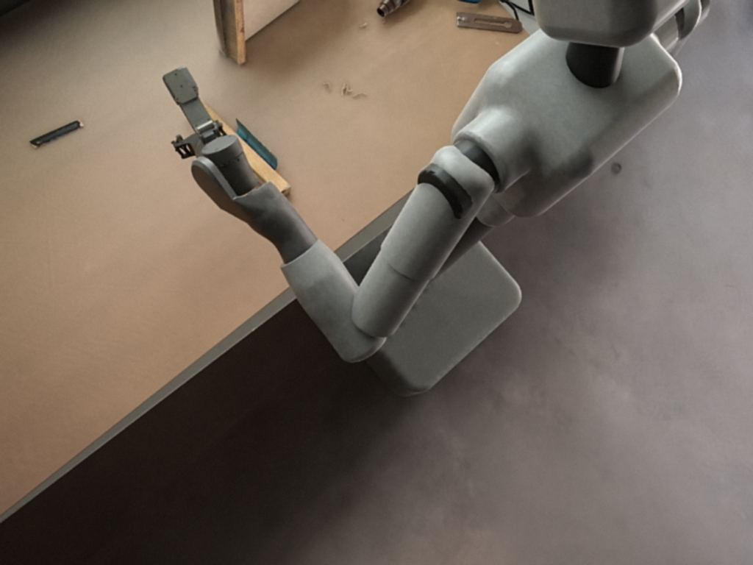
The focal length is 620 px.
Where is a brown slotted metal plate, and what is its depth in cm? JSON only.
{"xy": [463, 18], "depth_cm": 145.5}
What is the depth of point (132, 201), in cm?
122.2
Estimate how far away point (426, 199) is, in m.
0.814
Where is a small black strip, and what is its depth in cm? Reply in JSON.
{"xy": [66, 128], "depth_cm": 122.9}
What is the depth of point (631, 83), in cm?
82.6
